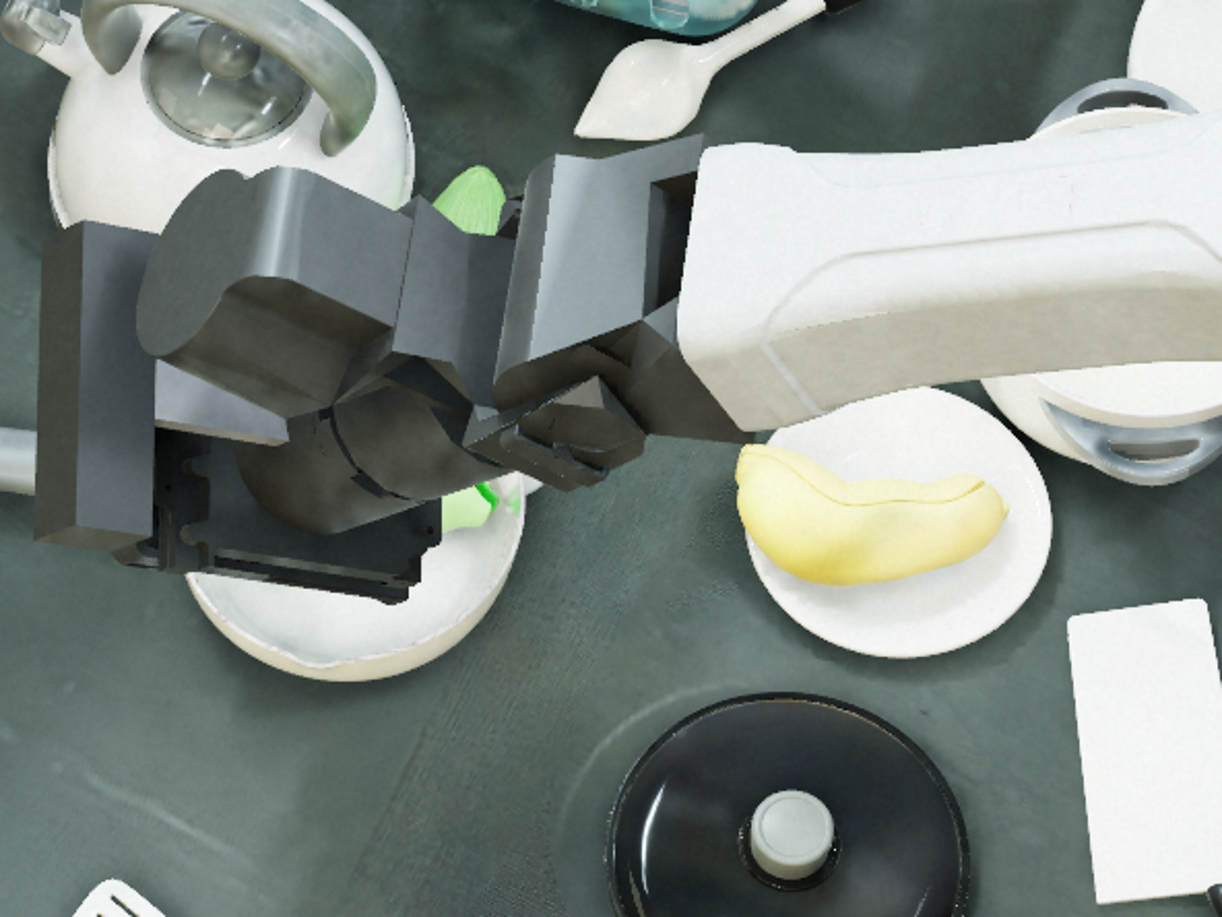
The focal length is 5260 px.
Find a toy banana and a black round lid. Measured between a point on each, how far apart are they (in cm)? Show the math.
Toy banana: at (892, 527), depth ≈ 171.3 cm
Black round lid: at (812, 893), depth ≈ 168.4 cm
Offset in the image plane ≈ 12.2 cm
Depth offset = 171.3 - 168.4 = 2.9 cm
Straight-line distance = √(offset in the image plane² + depth offset²) = √(12.2² + 2.9²) = 12.5 cm
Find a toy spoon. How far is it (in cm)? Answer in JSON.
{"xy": [628, 91], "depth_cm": 180.7}
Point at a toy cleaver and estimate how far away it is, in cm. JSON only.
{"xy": [1167, 734], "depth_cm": 171.7}
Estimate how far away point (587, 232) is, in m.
1.435
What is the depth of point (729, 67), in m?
1.825
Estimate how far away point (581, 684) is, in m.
1.732
